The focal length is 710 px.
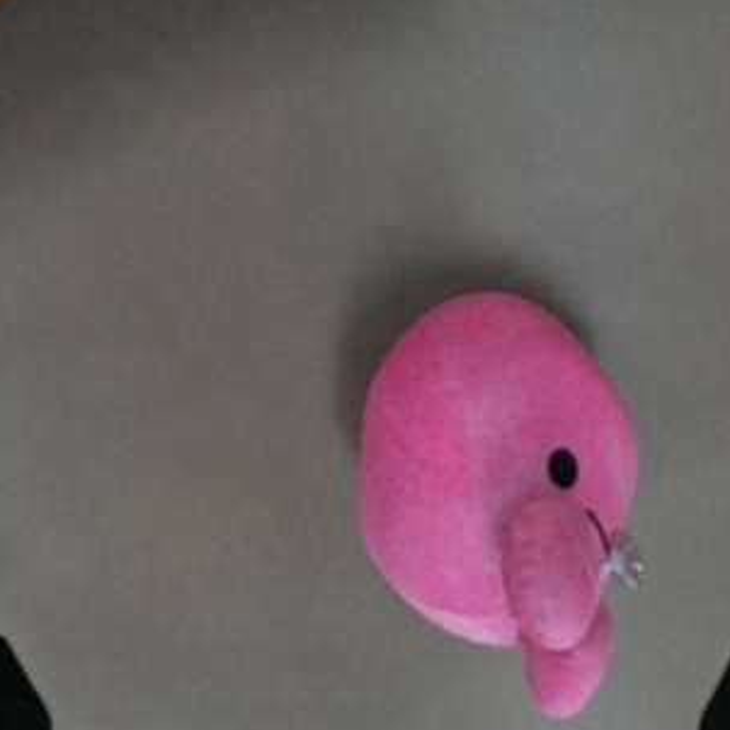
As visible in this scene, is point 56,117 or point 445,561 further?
point 56,117

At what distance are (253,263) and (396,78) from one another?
13.0 cm

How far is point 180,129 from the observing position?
36.6 cm

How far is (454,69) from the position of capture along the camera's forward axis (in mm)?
343

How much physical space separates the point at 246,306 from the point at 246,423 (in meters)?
0.083

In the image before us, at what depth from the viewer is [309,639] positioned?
0.563 m

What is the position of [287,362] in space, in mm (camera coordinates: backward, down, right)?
(-434, -2, -47)

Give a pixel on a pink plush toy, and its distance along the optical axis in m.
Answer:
[529, 445], 0.315 m

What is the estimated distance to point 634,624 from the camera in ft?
1.761

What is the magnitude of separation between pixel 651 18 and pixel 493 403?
21.7 centimetres

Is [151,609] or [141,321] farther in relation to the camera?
[151,609]

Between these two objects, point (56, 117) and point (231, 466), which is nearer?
point (56, 117)

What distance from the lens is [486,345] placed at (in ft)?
1.089

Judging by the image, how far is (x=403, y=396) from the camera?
0.337 meters

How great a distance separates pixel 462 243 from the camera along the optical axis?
390 millimetres

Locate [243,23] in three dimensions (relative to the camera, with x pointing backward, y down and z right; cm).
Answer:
(-33.7, -17.6, -6.3)

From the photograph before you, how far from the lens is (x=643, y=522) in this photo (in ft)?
1.578

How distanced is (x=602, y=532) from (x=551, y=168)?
0.191 metres
